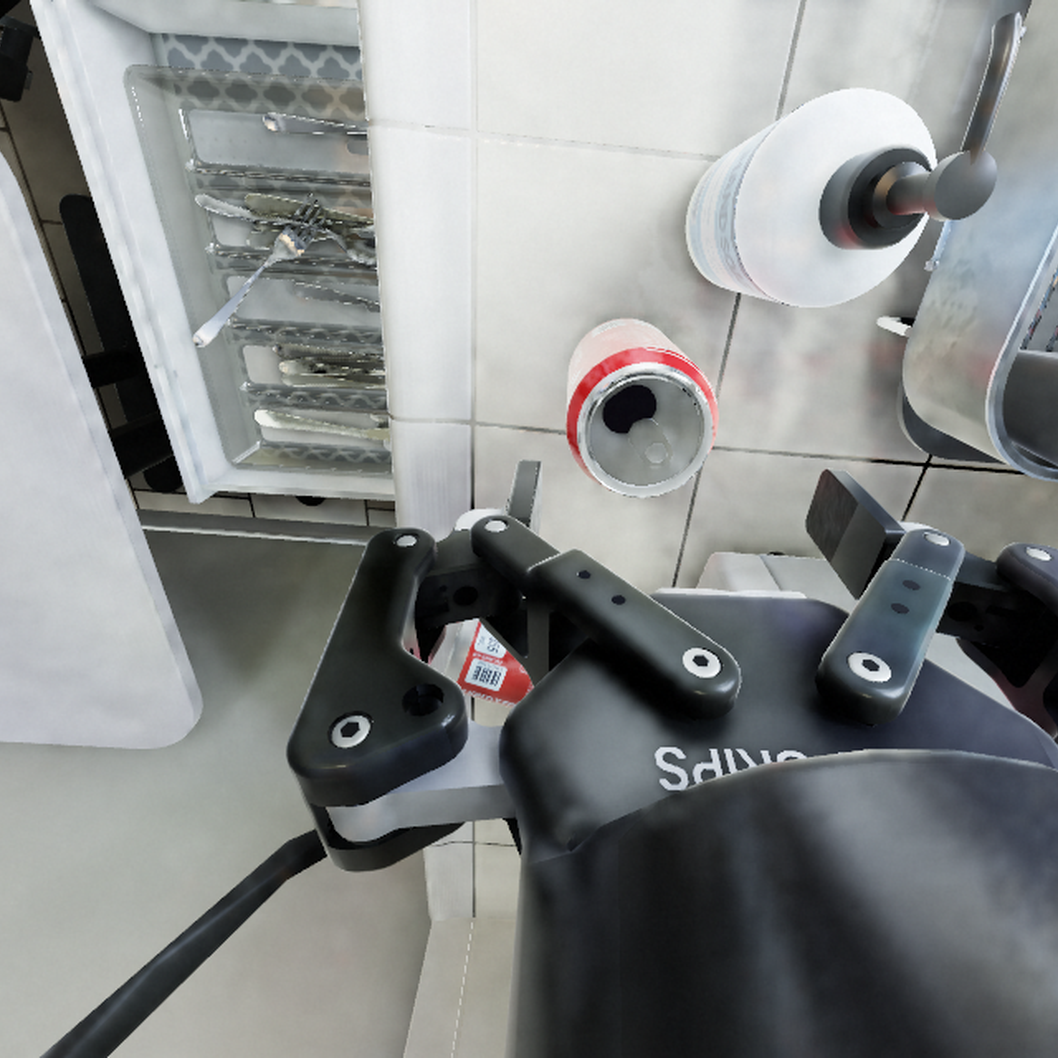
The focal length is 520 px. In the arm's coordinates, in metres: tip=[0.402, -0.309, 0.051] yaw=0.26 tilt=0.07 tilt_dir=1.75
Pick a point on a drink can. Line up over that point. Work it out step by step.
Drink can: pixel (653, 420)
Spot straight below the gripper: (652, 430)
Offset right in the picture: about 0.000 m
Offset up in the picture: about 0.004 m
Picture right, in the arm's axes = (cos(yaw), sin(yaw)) = (cos(0.26), sin(0.26)) = (0.966, 0.257)
Picture up, in the arm's axes = (-sin(yaw), cos(yaw)) = (-0.257, 0.966)
Move = offset right * picture right + offset up * picture up = 0.000 * (0.966, 0.257) + 0.004 * (-0.257, 0.966) = (-0.001, 0.004) m
New position = tip + move = (0.402, -0.309) + (-0.001, 0.004) = (0.401, -0.305) m
Distance to move = sqrt((-0.001)^2 + 0.004^2) = 0.004 m
Already lined up (within 0.02 m)? 0.004 < 0.02, so yes
